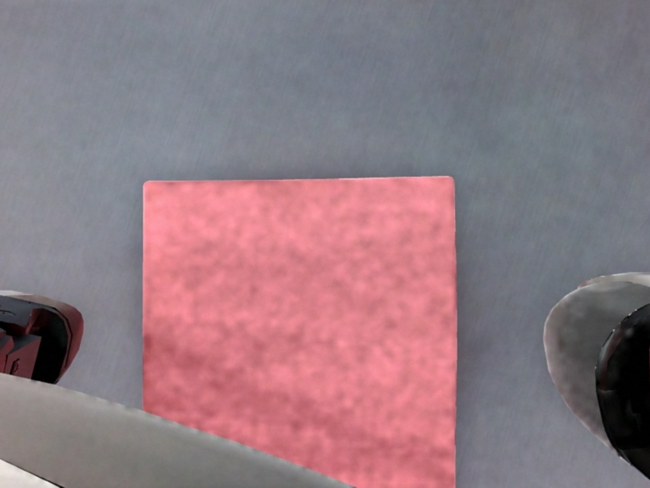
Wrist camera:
### what depth is the spot at pixel column 562, row 319 at
Reply in plain English.
Looks like 4.6 inches.

### depth check: the spot at pixel column 217, row 251 vs the spot at pixel column 257, row 66, which is farther
Reply in plain English.
Looks like the spot at pixel column 257, row 66.

### How distant is the spot at pixel column 217, row 251 from the spot at pixel column 223, row 415? Reply in plain English.
Estimated: 1.2 inches.

### When you look at this picture and think about how far things are from the camera, which would you say is nearer, the spot at pixel column 260, row 118 or the spot at pixel column 223, row 415? Reply in plain English.
Going with the spot at pixel column 223, row 415.

### Given the spot at pixel column 396, row 190 and the spot at pixel column 629, row 11, return the one farther from the camera. Reply in plain English.
That would be the spot at pixel column 629, row 11.

### How far from the spot at pixel column 396, row 190 is the spot at pixel column 257, row 66? Reply in plain English.
I get 3.1 inches.

